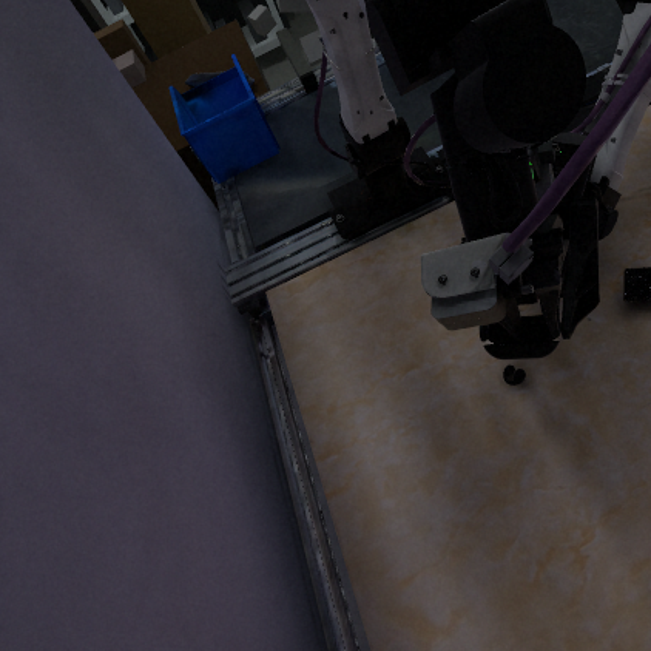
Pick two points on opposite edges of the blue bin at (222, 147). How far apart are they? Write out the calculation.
Real span: about 14.9 cm
Edge pixels: (186, 138), (258, 102)
Span in pixels = sqrt((258 - 186)^2 + (138 - 102)^2) = 80 px
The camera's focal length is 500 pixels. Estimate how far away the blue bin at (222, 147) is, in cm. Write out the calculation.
Depth = focal length * real span / span in pixels = 500 * 14.9 / 80 = 93.1 cm
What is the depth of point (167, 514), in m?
0.38
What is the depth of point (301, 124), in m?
1.04
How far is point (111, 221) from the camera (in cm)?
51.8
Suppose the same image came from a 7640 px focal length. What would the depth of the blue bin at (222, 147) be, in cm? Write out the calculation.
Depth = focal length * real span / span in pixels = 7640 * 14.9 / 80 = 1423.0 cm
